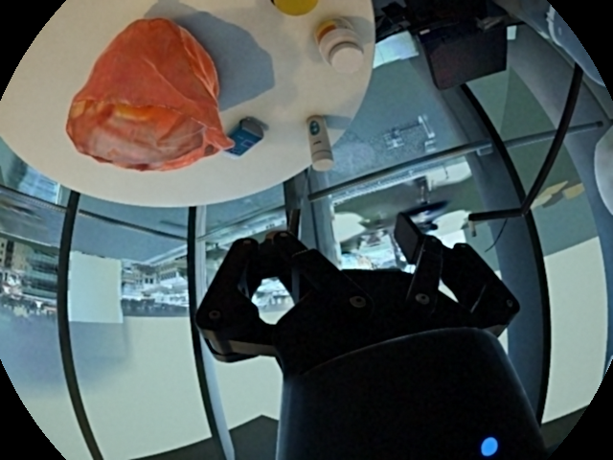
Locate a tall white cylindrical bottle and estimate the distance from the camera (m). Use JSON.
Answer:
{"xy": [317, 124], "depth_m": 0.420}

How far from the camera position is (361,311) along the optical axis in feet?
0.232

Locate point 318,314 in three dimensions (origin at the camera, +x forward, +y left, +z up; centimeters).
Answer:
(7.7, -0.4, -3.0)

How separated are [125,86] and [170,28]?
0.109 m

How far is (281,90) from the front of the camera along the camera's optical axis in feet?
1.172

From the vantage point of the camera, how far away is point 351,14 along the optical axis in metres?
0.219

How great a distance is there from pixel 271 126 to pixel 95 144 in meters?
0.342

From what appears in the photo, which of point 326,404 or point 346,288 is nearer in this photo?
point 326,404

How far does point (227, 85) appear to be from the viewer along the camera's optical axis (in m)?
0.325

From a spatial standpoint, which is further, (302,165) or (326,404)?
(302,165)

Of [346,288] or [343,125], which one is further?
[343,125]

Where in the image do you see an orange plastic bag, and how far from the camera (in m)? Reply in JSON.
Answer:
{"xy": [172, 96], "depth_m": 0.186}

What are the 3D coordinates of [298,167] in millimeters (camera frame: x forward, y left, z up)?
(619, 23, 174)

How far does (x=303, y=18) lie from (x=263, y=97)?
0.554 ft

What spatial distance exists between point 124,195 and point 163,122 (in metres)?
0.420

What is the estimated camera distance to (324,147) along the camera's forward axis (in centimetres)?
40.3

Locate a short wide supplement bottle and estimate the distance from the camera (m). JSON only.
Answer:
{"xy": [330, 28], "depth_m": 0.212}

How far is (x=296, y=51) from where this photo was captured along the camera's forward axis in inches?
11.02

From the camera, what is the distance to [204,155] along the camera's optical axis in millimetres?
306

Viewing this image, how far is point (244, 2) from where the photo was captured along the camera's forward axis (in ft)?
0.608
